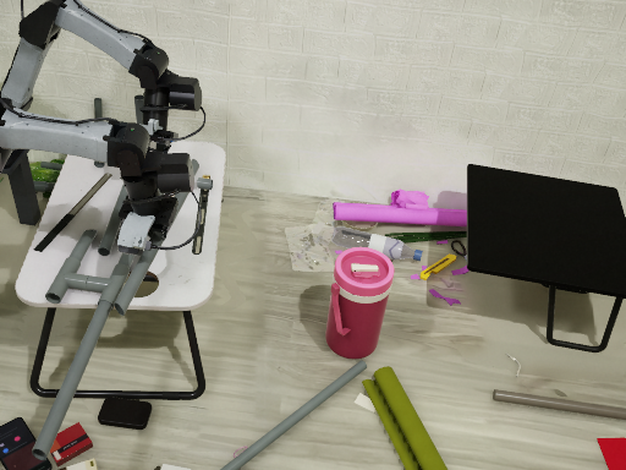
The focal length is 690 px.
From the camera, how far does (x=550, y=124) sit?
1.905 meters

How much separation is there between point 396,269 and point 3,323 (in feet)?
3.296

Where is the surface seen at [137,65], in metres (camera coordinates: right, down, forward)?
(-0.382, -0.368, 1.492)

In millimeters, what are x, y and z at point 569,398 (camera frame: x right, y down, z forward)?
(597, 381, 1599)

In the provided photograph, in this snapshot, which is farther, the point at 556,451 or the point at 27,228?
the point at 27,228

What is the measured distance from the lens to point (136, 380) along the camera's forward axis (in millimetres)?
1536

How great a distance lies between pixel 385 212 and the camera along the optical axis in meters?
1.966

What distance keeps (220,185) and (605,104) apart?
1.053 m

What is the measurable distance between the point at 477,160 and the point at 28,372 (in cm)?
132.1

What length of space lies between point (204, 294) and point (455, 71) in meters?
0.917

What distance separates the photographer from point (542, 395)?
159.8cm

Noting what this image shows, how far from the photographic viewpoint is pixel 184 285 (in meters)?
1.426

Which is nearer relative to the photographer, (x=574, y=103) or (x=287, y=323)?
(x=287, y=323)

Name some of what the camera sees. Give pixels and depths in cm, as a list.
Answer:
- grey pipe [566, 406]: 155.4 cm
- black power bank [124, 408]: 146.0 cm
- red card pack [71, 446]: 138.0 cm
- pink paper rolls [400, 206]: 199.6 cm
- clear packet [307, 242]: 191.8 cm
- green paper roll [413, 433]: 145.2 cm

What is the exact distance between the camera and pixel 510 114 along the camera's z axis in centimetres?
189.8

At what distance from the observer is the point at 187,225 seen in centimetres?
157.0

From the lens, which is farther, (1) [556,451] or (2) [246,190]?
(2) [246,190]

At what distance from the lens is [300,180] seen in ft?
6.820
